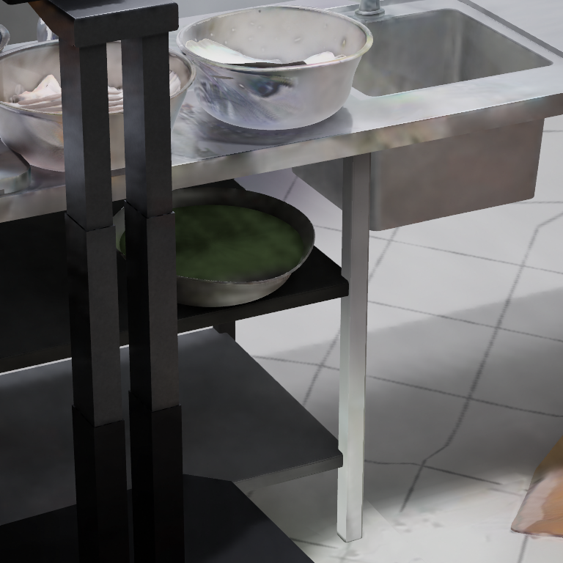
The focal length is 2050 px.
### Is the spot at pixel [144, 39] farther from the camera than the large metal bowl at [307, 105], or is it the other way around? Tell me briefly.
The large metal bowl at [307, 105], I'd say.

### Measure how far the spot at pixel [77, 386] and the large metal bowl at [307, 105] are from each other. A rough figure will do. Tell me briefly.
Roughly 0.6 m in a straight line.

### So how far away from us is the spot at pixel [88, 412] in this picture? A rough figure will do. Answer in a sentence.
It's 3.0 m away.

### does the spot at pixel [5, 542] sit further than 2 m away from the lens
Write 1 for yes and 0 for no.
1

### Is the spot at pixel [457, 53] nearer the camera than the spot at pixel [77, 386], or is it the reverse? Tell me briefly.
Should be the spot at pixel [77, 386].

### I'd like the distance from the camera to the spot at pixel [295, 44]. A rough figure will do. Answer in a sentence.
The spot at pixel [295, 44] sits about 3.6 m away.

### How far away from the viewer does the spot at pixel [292, 90] sit? A rough figure will do. Answer in a sentence.
It's 3.3 m away.

